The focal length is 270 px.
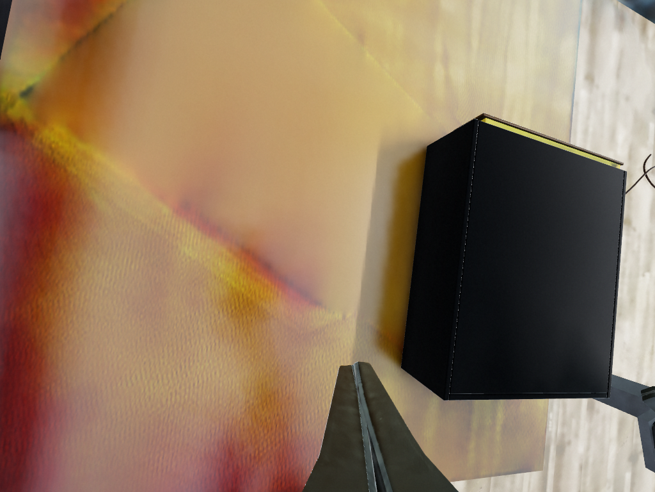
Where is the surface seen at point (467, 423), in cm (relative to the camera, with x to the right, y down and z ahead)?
(16.2, 20.4, 31.7)

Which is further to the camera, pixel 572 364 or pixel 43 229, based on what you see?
pixel 572 364

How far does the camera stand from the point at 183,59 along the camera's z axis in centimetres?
23.7

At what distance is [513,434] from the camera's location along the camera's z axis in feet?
1.103

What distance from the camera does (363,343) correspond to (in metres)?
0.281

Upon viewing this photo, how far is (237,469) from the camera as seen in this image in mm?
245

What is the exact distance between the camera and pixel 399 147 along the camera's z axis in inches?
11.69

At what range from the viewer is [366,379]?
71 millimetres

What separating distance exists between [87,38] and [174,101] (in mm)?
75

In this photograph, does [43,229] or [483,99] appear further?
[483,99]

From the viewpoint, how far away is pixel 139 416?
224 millimetres

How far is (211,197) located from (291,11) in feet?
0.649

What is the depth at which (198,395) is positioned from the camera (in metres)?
0.237

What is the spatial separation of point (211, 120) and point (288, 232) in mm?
120

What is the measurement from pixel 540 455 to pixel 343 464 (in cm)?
46.4

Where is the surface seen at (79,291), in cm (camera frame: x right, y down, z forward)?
(-19.3, 3.6, 21.4)

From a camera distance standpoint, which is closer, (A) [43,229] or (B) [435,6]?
(A) [43,229]
